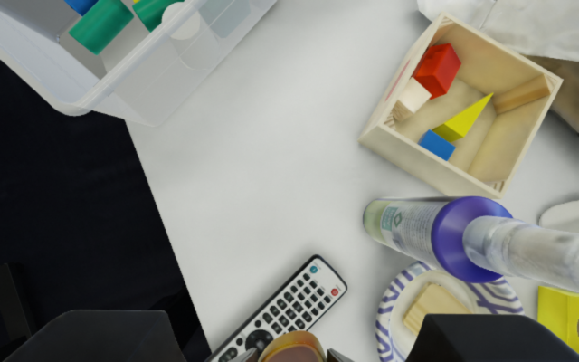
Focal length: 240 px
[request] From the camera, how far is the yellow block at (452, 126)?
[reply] 25.4cm.
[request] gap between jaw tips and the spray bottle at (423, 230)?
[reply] 10.8cm.
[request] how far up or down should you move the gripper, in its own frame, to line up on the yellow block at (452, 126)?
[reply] Up 11.7cm.
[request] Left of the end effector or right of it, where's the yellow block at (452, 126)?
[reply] Right.
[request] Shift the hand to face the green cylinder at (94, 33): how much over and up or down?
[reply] Left 20.7cm, up 21.1cm.
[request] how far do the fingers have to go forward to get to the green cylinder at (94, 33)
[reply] 18.0cm.
